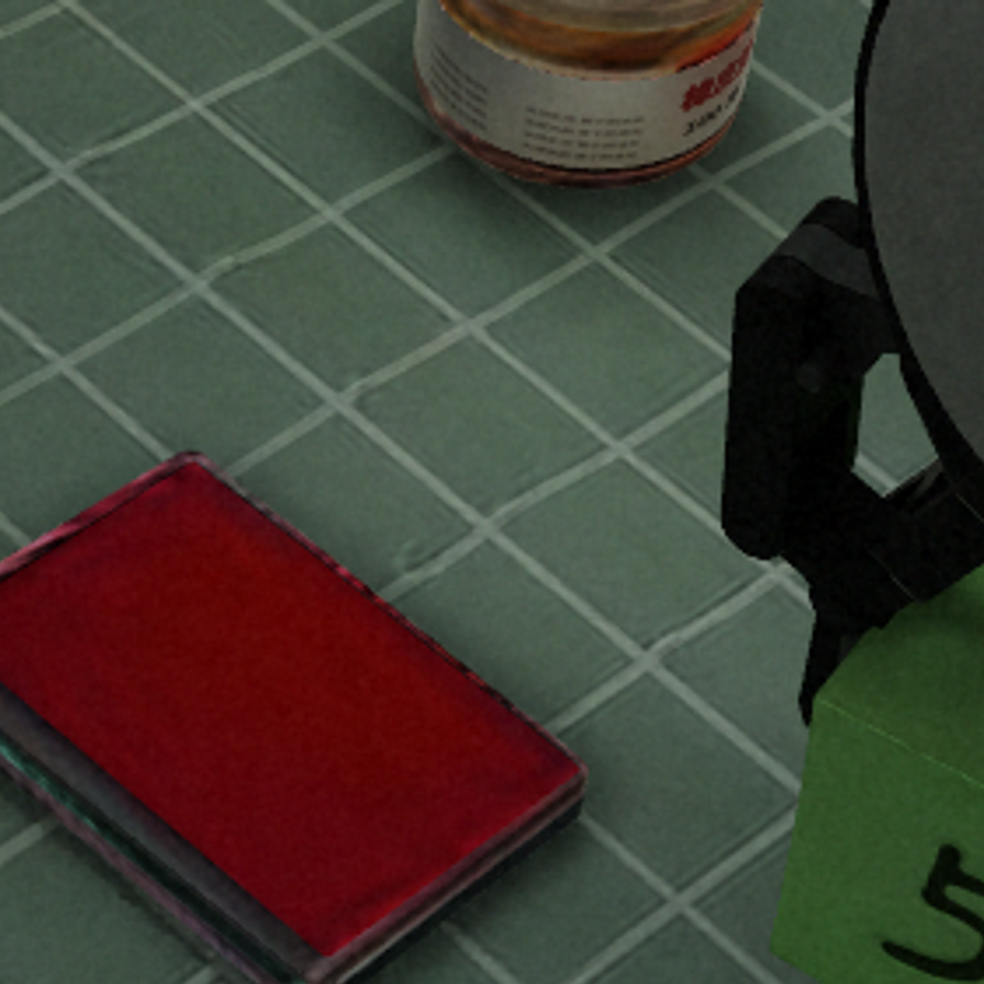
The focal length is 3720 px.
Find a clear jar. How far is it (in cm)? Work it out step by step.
Position in the image: (586, 110)
Edges: (420, 94), (741, 94)
Apparent size = 741 - 420 = 321 px
Actual size ≈ 7.5 cm
Distance = focal length · actual size / apparent size = 3720 · 7.5 / 321 = 86.9 cm
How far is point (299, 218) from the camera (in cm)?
84.6
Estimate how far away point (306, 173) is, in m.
0.856
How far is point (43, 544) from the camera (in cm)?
75.9
